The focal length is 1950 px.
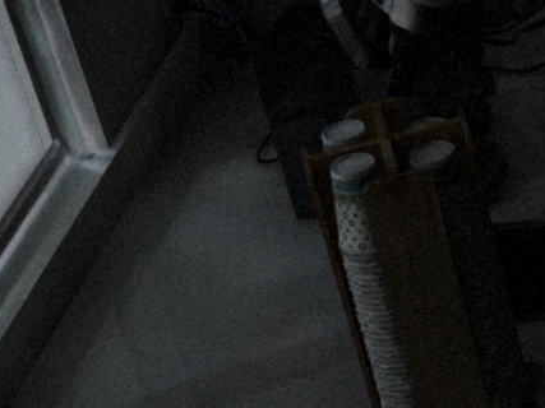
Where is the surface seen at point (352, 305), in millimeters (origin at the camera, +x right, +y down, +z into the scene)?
(112, 141, 2709)

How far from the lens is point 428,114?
3.18 meters

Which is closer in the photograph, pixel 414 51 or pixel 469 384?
pixel 469 384

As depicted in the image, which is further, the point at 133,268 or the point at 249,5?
the point at 249,5

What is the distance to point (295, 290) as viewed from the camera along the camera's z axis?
3216 mm

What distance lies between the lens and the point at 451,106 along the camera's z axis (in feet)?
10.43

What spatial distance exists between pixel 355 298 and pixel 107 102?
112.2 cm

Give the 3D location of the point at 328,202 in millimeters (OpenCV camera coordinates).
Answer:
(76, -3, 2628)

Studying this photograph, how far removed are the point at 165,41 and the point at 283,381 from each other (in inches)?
44.01

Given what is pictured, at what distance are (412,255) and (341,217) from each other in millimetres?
107

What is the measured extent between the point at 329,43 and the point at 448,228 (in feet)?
2.40

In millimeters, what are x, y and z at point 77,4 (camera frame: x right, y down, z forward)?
(-354, -363, 3530)

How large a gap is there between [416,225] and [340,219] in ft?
0.35

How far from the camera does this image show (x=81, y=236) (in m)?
3.42

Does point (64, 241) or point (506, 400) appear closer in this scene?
point (506, 400)

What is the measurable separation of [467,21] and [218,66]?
1197mm

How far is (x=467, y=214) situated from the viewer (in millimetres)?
2567

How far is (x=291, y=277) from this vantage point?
10.674ft

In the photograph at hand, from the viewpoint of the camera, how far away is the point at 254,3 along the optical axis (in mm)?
4104

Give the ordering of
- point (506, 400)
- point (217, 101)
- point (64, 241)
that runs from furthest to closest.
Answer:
1. point (217, 101)
2. point (64, 241)
3. point (506, 400)

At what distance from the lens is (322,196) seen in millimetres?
2624

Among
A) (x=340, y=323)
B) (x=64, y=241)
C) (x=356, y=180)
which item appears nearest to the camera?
(x=356, y=180)

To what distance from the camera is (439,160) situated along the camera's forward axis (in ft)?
8.32
